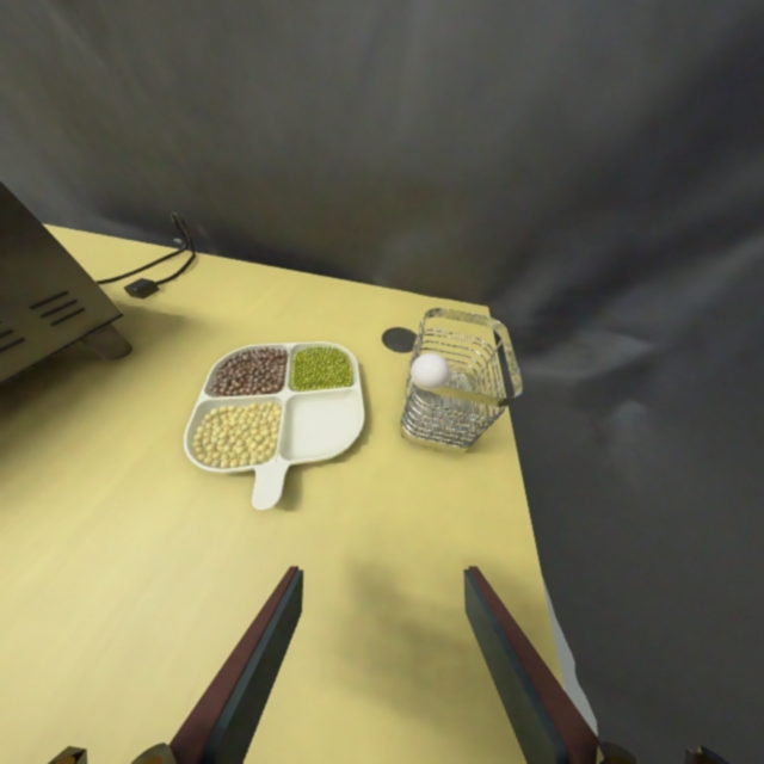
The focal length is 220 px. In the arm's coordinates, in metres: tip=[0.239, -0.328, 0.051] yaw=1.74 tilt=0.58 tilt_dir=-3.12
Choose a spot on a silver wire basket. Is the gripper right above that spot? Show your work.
Silver wire basket: at (444, 417)
Where the gripper would land: (375, 568)
Error right in the picture ≈ 0.077 m
Error up in the picture ≈ 0.133 m
Picture right, in the arm's axes = (cos(yaw), sin(yaw)) = (cos(1.74), sin(1.74)) = (-0.168, 0.986)
Picture up, in the arm's axes = (-sin(yaw), cos(yaw)) = (-0.986, -0.168)
Move = error right × picture right + error up × picture up = 0.077 × (-0.168, 0.986) + 0.133 × (-0.986, -0.168) = (-0.144, 0.054) m
New position = tip + move = (0.239, -0.328) + (-0.144, 0.054) = (0.095, -0.274) m
Length of the move = √((-0.144)² + 0.054²) = 0.154 m
Lined up (within 0.02 m)? 0.154 ≥ 0.02, so no
